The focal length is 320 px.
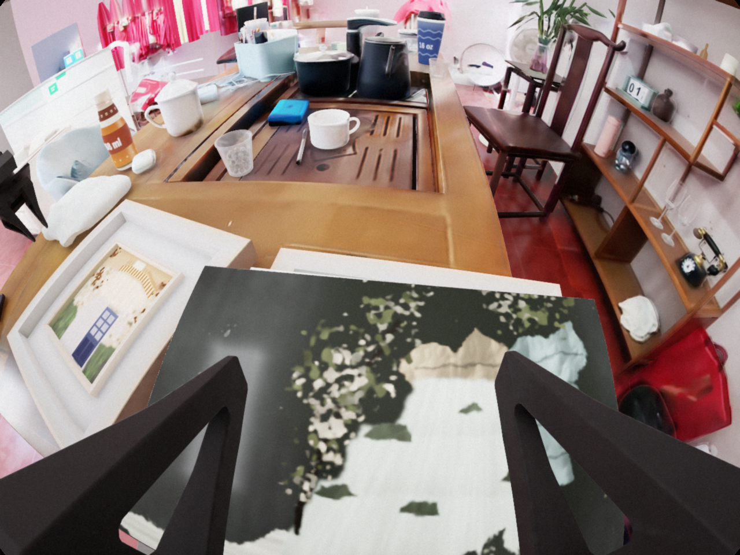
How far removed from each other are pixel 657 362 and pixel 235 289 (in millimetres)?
1306

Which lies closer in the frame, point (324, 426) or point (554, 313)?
point (324, 426)

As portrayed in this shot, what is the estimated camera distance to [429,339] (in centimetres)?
18.0

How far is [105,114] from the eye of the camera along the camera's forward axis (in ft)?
1.204

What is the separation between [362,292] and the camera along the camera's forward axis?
20.0 cm

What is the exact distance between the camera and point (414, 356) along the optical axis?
17.4cm

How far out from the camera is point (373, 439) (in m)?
0.146

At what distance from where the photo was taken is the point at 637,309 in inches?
35.33

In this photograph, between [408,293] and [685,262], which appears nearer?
[408,293]

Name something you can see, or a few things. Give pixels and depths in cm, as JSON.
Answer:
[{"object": "white cloth", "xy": [632, 319], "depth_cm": 89.7}, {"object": "small white cup", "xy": [324, 122], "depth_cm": 56.1}, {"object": "high backed chair", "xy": [535, 143], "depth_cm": 113.7}, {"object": "white lidded mug", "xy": [182, 115], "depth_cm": 48.7}, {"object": "plant stand", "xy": [525, 69], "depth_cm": 130.3}]

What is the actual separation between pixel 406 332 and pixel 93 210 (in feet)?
1.593

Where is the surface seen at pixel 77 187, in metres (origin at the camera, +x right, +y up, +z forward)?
(-0.532, 0.164, 0.384)

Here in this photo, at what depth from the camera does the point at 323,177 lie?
48.3 centimetres

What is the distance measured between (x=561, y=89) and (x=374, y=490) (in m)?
1.666

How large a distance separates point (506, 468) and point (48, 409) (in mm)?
354

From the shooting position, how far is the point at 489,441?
0.142 m

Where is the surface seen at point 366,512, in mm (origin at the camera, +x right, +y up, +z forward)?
(-2, -113, 123)

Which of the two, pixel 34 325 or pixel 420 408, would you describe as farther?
pixel 34 325
